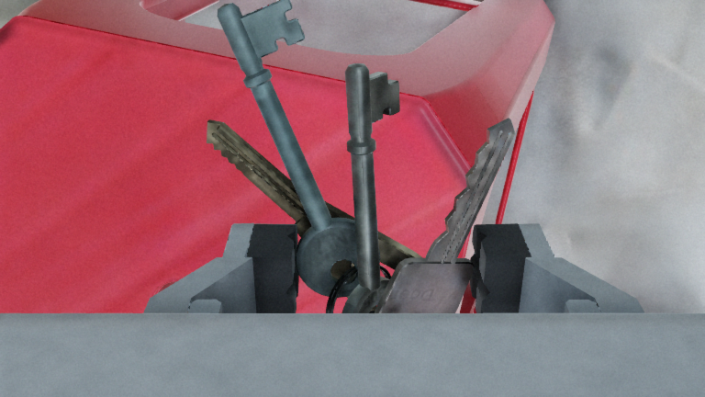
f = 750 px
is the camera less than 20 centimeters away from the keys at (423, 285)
Yes.
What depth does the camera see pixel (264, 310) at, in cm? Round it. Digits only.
16
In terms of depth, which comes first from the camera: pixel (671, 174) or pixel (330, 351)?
pixel (330, 351)
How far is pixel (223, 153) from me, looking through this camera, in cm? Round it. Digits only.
17
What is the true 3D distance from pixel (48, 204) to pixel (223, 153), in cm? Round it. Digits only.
26
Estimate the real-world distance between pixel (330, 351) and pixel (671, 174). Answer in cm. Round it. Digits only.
72
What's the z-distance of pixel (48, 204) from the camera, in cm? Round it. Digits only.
40
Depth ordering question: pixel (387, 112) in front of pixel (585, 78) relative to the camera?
Yes.
